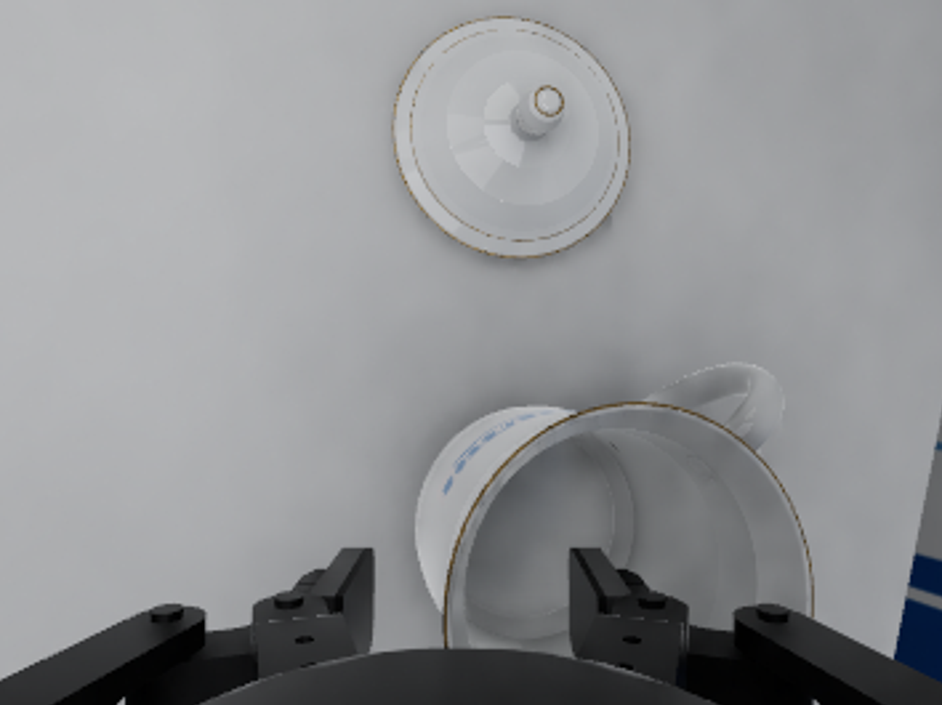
- if the hand moves 20 centimeters straight ahead, does it still fall short of the white lid near 480,121
- no
- How far across, left or right, is the surface at 823,363 from the jaws? A rough figure will do.
- right: 14 centimeters
- To center the gripper on the surface at 198,280, go left or right?
- left
- how far in front of the tool tip is the surface at 823,363, along the approach
A rough figure will do.
- 13 centimeters
- 17 centimeters forward along the gripper axis — would that still leave it short of the surface at 198,280?
- no
